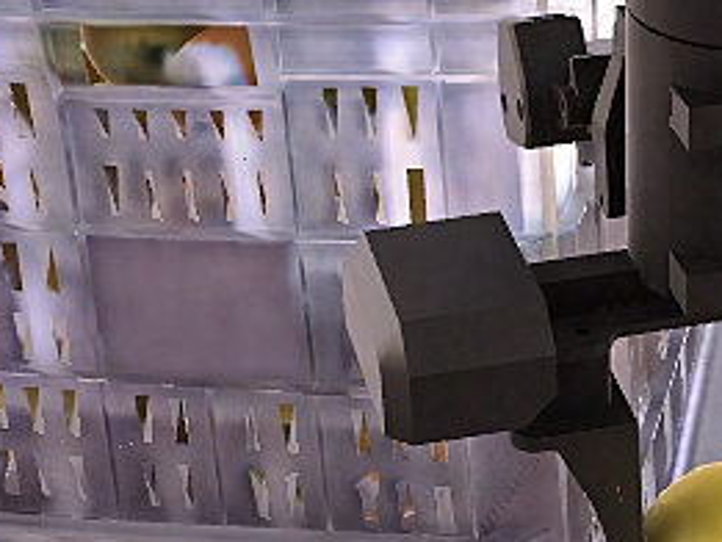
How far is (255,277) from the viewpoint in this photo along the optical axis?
3.110ft

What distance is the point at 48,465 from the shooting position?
1024 millimetres

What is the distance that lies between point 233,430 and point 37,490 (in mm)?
107

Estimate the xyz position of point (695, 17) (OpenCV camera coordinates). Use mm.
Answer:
(70, -53, 485)

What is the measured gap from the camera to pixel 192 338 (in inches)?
38.18

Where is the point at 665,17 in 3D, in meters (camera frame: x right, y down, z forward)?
(0.065, -0.054, 0.491)

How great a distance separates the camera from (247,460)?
0.991 m

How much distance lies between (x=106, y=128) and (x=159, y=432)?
138 millimetres

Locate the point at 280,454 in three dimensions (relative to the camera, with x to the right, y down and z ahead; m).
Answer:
(-0.035, 0.079, 0.986)

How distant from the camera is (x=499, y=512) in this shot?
0.967 metres

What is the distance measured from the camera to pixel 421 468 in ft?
3.178

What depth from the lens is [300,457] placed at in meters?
0.982

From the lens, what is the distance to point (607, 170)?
0.545 m

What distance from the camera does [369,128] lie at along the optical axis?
90.4 centimetres
